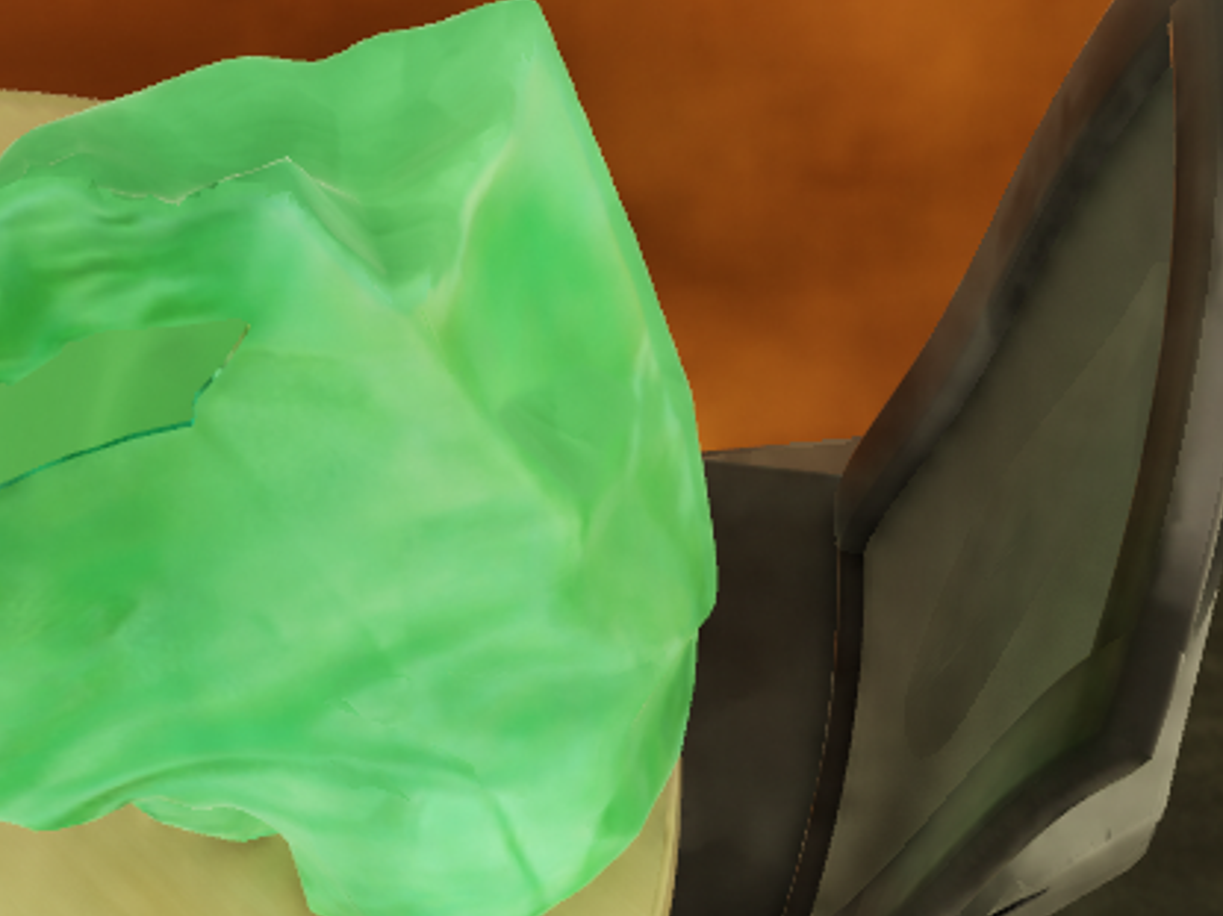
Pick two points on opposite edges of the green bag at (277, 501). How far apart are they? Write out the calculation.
Real size ≈ 33.7 cm
Opposite edges: (187, 830), (408, 29)
Size in the image = √((408 - 187)² + (830 - 29)²) = 831 px
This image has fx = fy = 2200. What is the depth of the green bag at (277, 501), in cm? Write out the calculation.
Depth = focal length · real size / size in the image = 2200 · 33.7 / 831 = 89.2 cm
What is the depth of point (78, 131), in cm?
75.9
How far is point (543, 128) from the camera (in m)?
0.853
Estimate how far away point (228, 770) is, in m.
0.890
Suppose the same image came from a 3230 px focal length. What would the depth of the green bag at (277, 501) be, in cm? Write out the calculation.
Depth = focal length · real size / size in the image = 3230 · 33.7 / 831 = 131.0 cm
